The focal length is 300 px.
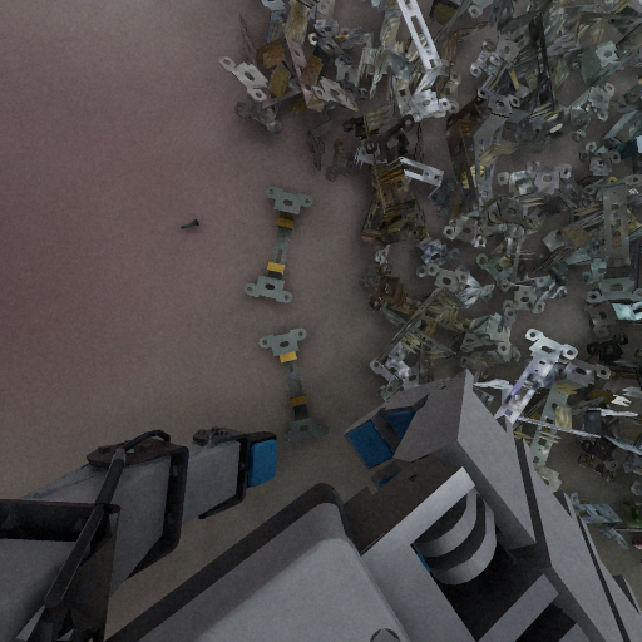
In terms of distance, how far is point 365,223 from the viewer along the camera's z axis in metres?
0.23

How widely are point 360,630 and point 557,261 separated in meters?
0.27

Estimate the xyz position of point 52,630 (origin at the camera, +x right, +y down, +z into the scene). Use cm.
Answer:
(-5.2, 6.0, 5.8)

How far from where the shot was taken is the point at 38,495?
0.285 feet

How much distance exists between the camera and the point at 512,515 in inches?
2.65

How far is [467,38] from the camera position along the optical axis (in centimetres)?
23.5

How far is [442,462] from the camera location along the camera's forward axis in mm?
73

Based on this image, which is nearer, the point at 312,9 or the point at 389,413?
the point at 389,413

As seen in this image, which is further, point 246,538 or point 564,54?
point 564,54

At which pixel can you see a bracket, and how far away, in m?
(314,429), 0.211 m

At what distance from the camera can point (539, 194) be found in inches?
8.29

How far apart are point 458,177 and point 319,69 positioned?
0.12 m

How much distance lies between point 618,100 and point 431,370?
26.3 centimetres

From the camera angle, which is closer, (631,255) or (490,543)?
(490,543)

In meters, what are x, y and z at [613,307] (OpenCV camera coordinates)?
(0.240, -0.011, 0.244)

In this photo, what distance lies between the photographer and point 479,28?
0.22 metres

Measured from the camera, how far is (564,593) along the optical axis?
64 mm

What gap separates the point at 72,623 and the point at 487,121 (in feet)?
1.00
